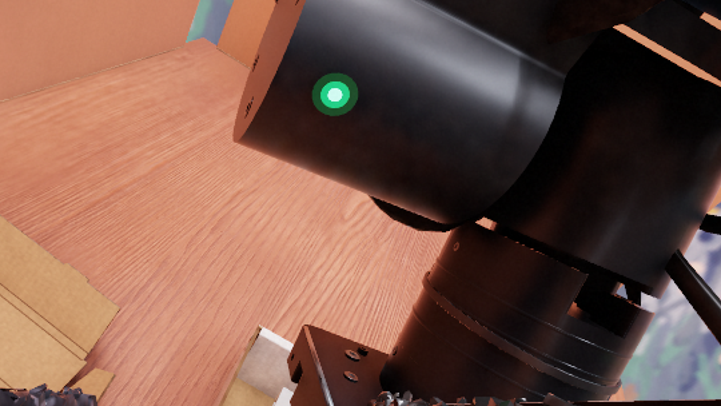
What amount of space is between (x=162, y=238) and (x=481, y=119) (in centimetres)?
45.0

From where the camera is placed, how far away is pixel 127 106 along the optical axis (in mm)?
642

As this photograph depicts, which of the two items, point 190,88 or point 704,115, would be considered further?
point 190,88

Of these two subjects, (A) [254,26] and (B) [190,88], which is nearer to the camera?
(B) [190,88]

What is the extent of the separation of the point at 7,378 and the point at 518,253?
348 mm

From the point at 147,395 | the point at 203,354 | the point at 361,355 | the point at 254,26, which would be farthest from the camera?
the point at 254,26

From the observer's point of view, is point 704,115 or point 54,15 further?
point 54,15

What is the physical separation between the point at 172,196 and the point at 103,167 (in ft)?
0.255

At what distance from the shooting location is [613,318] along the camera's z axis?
0.459ft

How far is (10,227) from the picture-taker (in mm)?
360

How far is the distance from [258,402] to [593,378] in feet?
1.093

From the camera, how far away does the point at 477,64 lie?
110 mm

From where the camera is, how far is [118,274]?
17.37 inches

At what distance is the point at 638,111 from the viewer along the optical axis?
0.425 feet

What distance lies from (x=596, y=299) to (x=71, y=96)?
62.6cm

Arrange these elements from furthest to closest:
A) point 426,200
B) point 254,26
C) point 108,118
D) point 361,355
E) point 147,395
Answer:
point 254,26 > point 108,118 > point 147,395 > point 361,355 > point 426,200

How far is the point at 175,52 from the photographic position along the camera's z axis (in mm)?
822

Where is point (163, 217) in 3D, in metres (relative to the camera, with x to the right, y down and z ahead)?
(-0.203, 0.014, 0.525)

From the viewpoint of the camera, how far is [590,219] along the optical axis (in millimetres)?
131

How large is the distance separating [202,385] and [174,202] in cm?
22.0

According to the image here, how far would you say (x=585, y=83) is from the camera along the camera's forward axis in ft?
0.443

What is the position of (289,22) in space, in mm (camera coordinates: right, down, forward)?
(-15, -37, 107)

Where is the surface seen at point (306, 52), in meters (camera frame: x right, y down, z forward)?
(-0.010, -0.028, 0.099)
